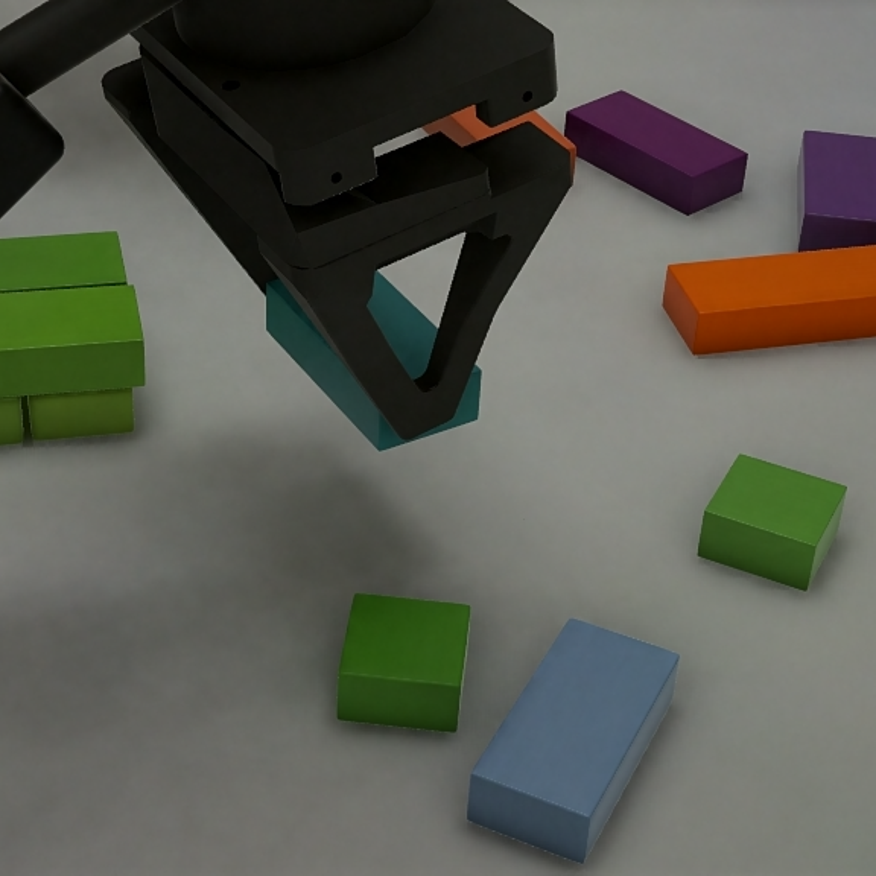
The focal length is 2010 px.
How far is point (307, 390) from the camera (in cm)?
56.7
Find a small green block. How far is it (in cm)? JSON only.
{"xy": [406, 685], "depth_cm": 45.1}
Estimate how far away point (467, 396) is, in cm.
48.1
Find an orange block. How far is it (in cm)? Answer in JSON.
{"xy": [837, 309], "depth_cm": 59.0}
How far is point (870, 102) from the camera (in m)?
0.727
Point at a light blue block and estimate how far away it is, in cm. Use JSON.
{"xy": [545, 782], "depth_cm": 42.6}
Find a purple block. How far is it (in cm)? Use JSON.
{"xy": [707, 171], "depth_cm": 65.0}
